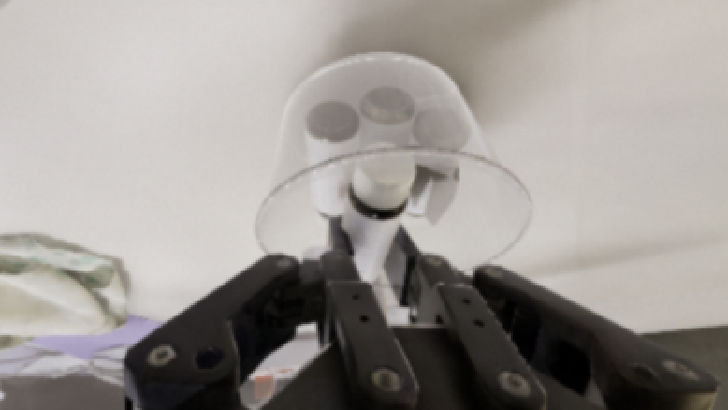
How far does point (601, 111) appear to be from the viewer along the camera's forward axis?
21.1cm

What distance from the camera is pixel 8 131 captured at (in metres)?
0.181

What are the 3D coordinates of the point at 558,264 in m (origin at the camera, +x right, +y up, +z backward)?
(0.183, -0.054, -0.387)

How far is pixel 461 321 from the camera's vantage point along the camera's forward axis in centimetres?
9.5

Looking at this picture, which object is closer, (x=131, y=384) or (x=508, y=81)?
(x=131, y=384)

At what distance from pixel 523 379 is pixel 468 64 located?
14.2cm

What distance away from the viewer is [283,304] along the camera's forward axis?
0.388ft

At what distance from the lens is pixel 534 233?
32.7cm

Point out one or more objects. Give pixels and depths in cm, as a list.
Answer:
- small bottle (362,231): 14.4 cm

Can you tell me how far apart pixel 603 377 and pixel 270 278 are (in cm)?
8.7

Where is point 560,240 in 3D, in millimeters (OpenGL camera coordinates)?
(164, -27, -342)

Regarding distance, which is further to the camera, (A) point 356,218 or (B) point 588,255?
(B) point 588,255

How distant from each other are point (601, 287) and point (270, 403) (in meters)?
0.464

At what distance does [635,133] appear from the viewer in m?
0.230

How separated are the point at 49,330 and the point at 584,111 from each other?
50.8 centimetres

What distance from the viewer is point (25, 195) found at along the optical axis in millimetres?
231

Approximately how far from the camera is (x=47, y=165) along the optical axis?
208 mm

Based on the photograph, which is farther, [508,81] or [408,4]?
[508,81]
